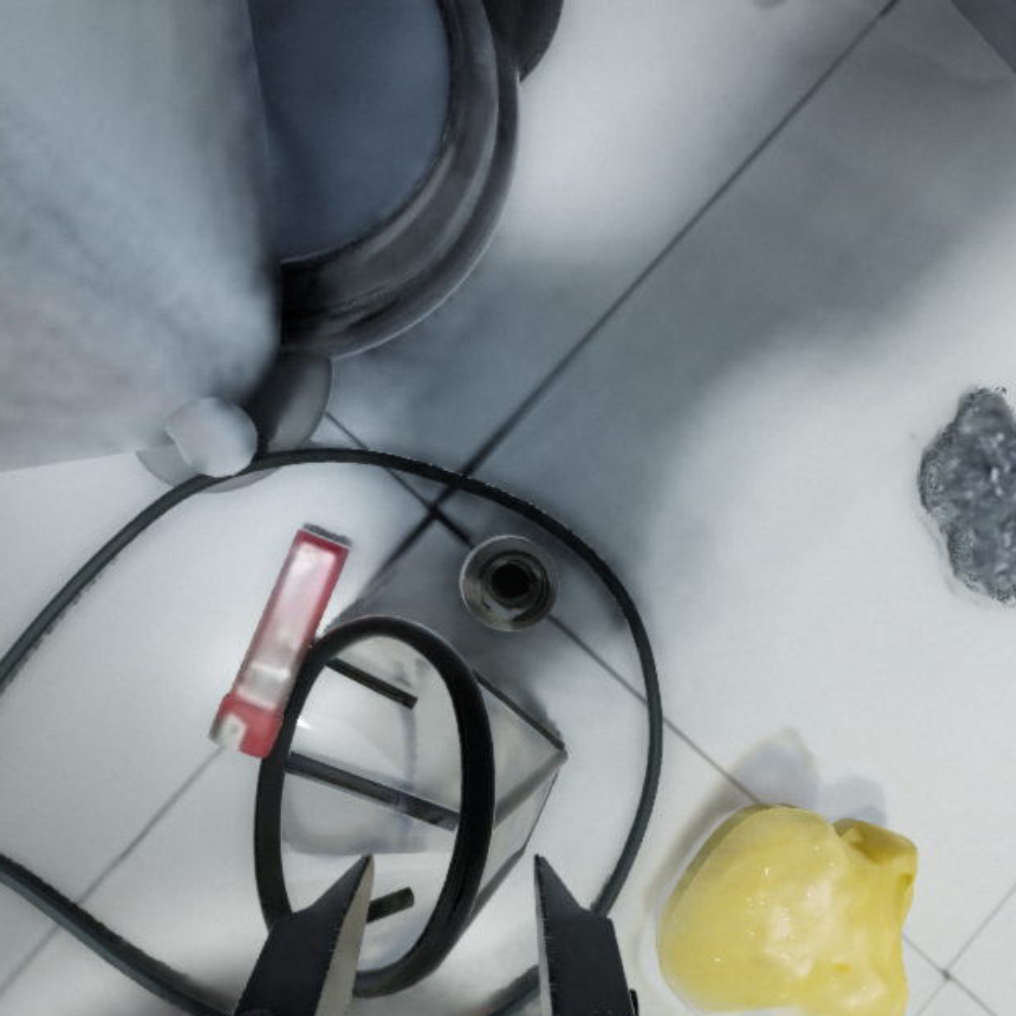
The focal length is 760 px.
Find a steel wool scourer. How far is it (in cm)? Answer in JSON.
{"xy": [997, 471], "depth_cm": 30.9}
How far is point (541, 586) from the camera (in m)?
0.283
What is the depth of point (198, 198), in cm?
9.4
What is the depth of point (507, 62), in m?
0.283
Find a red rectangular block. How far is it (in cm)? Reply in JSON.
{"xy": [294, 588], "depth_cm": 28.5}
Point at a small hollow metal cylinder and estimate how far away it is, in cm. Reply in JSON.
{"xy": [525, 581], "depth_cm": 29.6}
